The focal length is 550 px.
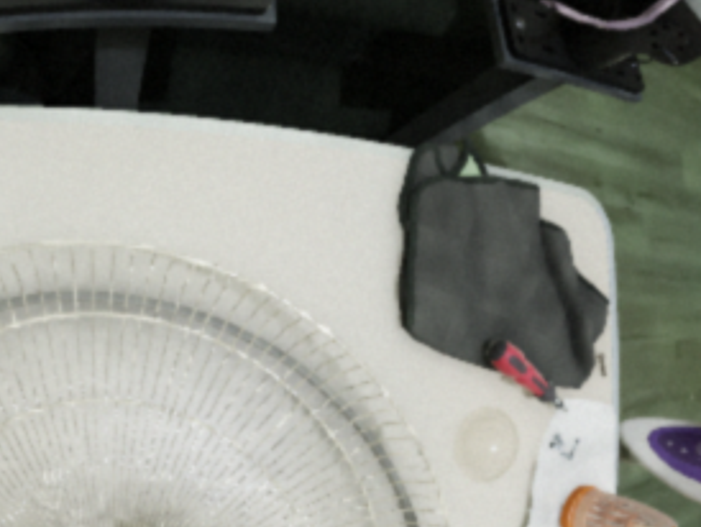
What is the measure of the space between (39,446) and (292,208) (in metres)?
0.22

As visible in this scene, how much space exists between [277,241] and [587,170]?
1.16m

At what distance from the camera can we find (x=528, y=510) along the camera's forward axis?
1.356ft

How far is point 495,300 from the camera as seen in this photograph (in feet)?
1.36

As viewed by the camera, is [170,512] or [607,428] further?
[607,428]

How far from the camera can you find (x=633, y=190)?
4.506 ft

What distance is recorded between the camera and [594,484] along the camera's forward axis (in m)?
0.45

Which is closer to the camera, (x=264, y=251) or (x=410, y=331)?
(x=264, y=251)

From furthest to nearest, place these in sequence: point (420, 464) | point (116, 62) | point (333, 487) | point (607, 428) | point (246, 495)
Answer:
point (607, 428), point (116, 62), point (420, 464), point (333, 487), point (246, 495)

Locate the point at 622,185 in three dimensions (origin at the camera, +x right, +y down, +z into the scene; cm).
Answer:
(72.7, -22.8, 135.5)

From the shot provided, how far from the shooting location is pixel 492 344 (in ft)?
1.30

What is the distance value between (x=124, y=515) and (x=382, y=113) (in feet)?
2.21

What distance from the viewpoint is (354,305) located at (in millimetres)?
377

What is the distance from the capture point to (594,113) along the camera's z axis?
4.432 ft

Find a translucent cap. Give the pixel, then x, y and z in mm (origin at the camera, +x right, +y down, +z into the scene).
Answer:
[495,446], at (102, 129, 366)

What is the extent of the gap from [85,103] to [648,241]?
1.38m

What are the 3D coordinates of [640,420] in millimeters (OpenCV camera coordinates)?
(330, 173, 546)

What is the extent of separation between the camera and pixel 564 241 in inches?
17.55
